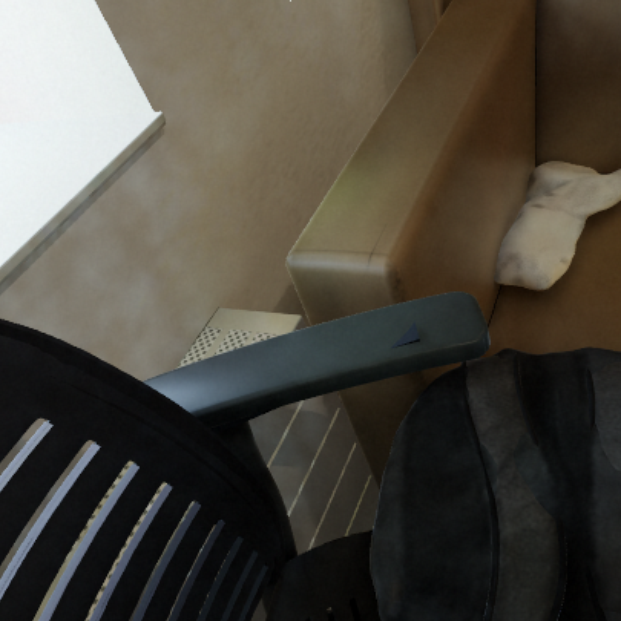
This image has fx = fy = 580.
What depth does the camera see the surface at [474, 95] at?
0.606m

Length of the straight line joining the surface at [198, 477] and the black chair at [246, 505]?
0.048m

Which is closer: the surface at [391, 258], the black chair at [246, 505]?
The black chair at [246, 505]

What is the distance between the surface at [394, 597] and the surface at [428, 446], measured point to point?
0.133m

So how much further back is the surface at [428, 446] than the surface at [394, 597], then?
0.083m

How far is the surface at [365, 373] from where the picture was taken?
0.354m

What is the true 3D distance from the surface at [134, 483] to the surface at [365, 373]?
0.142m

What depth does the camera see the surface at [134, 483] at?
0.314m

